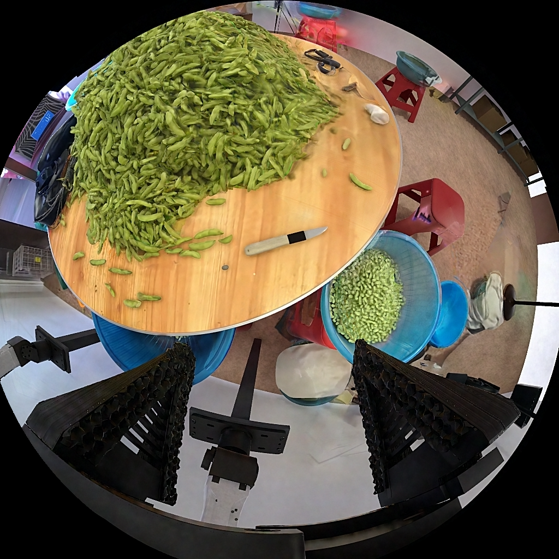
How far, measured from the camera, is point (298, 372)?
93.5cm

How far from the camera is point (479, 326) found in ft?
3.339

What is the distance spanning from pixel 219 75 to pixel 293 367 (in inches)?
42.55

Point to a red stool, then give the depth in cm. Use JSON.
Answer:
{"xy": [444, 215], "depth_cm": 68.8}

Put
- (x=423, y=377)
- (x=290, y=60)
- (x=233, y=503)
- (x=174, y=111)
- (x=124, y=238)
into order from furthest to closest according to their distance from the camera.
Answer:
1. (x=290, y=60)
2. (x=124, y=238)
3. (x=174, y=111)
4. (x=233, y=503)
5. (x=423, y=377)

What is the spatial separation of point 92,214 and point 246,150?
420 millimetres

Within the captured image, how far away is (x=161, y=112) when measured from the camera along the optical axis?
0.226 meters

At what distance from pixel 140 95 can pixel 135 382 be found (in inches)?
16.84

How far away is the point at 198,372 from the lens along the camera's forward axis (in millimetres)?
394

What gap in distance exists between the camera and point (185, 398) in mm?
79

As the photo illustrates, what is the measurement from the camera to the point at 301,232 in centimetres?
36.2

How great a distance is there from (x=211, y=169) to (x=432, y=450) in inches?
16.24

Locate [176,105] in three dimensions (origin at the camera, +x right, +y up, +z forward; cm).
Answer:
(-17.3, 29.2, 22.4)

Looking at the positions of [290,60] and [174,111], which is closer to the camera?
[174,111]

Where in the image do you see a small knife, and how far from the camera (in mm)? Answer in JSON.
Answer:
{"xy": [284, 239], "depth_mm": 356}

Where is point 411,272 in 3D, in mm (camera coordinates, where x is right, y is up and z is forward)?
(451, 25, 602)

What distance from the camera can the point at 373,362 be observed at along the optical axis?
2.82 inches

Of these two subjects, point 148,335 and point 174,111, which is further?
point 148,335

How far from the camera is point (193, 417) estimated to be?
323 mm
